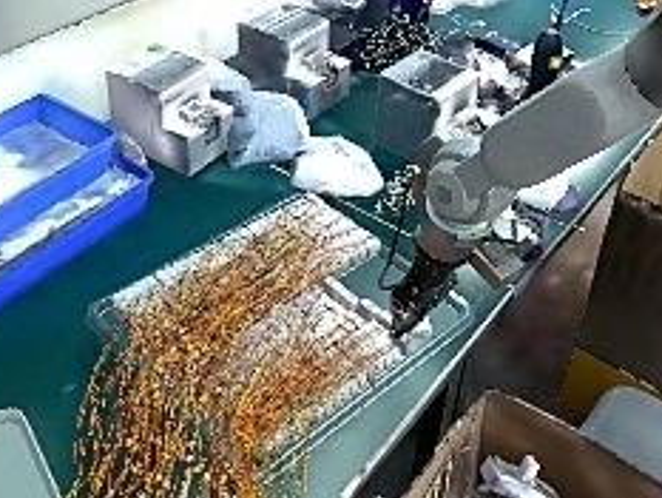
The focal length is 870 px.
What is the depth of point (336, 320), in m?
1.168
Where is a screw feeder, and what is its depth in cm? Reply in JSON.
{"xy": [157, 118], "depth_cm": 145.7}
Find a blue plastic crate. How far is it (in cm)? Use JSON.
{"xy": [44, 160], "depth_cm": 138.3}
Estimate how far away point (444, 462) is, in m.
1.211
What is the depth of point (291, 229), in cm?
131.5
